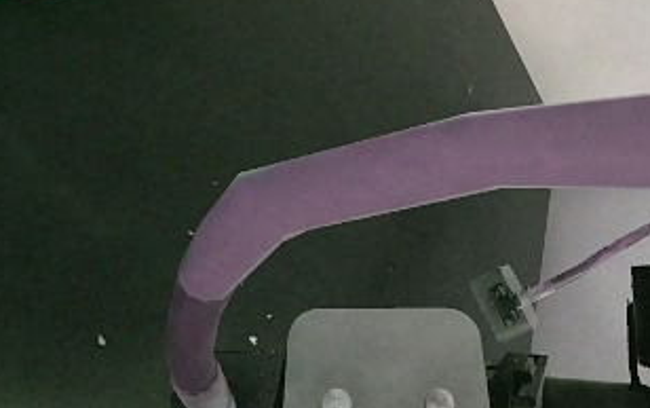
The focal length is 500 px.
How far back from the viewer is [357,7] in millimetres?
399

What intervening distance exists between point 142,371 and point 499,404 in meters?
0.200

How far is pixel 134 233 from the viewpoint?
0.256 meters

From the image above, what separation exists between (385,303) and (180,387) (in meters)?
0.351

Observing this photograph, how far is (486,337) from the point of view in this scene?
0.571 m

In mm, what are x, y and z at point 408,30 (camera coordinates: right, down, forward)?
(79, -160, 457)

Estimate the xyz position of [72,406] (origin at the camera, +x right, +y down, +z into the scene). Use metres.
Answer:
(-0.112, 0.091, 0.233)

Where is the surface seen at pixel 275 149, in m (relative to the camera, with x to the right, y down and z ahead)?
(-0.031, -0.036, 0.329)

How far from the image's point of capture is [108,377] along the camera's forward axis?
24.5 centimetres

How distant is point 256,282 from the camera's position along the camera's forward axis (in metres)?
0.314

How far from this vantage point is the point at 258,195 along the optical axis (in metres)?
0.046

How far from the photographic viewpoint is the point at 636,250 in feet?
2.364

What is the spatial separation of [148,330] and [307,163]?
0.799ft

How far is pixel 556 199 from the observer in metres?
0.835

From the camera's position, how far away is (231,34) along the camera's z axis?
0.998ft
